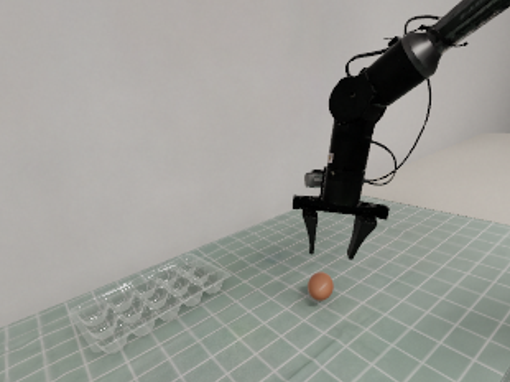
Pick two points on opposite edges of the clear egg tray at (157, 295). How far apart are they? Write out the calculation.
Real size ~ 24.1 cm
Edge pixels: (83, 335), (218, 268)
Apparent size = sqrt((218 - 83)**2 + (335 - 268)**2) = 151 px
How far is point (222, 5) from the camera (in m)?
0.634
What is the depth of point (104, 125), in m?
0.560
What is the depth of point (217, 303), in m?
0.536
